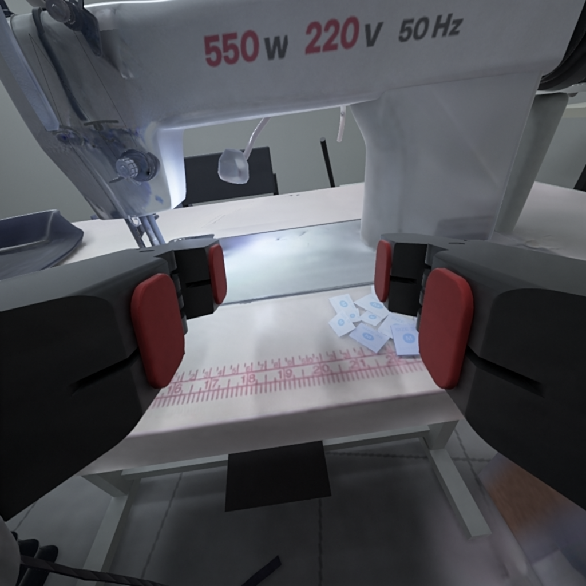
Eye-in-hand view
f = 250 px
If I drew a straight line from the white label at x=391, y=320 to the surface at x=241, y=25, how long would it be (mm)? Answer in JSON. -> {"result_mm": 235}
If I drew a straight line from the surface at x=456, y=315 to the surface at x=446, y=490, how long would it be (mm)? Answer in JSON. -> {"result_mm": 907}
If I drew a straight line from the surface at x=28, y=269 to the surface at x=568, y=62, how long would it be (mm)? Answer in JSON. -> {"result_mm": 647}
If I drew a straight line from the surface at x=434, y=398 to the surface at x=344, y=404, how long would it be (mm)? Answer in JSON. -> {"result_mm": 56}
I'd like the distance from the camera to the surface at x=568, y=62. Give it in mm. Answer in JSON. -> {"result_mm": 207}
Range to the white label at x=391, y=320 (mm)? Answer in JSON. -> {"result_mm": 196}
